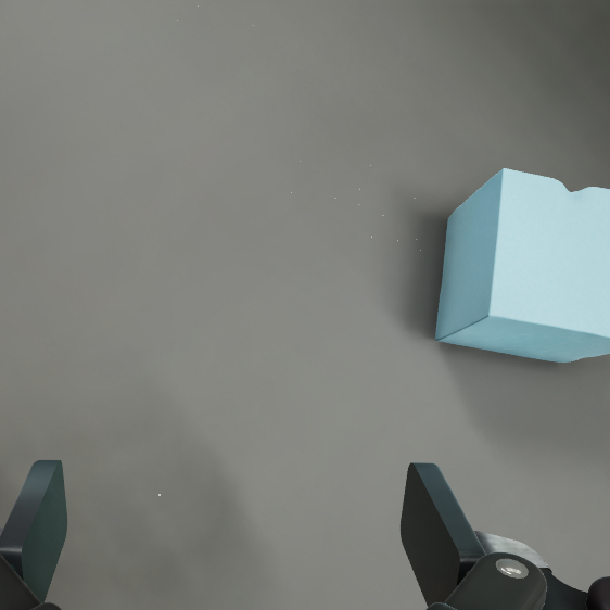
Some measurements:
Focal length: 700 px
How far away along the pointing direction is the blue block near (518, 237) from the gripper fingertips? ~0.095 metres
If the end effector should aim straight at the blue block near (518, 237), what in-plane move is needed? 0.111 metres to the right and 0.041 metres up
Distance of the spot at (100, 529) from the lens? ~0.294 metres
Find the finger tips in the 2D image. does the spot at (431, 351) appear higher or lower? Higher
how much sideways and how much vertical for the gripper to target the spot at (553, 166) 0.158 metres to the right and 0.059 metres up
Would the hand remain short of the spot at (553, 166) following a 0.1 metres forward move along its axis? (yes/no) Yes
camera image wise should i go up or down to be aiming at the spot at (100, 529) Down
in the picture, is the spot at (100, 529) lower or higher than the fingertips Lower
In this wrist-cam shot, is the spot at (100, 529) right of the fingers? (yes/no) No
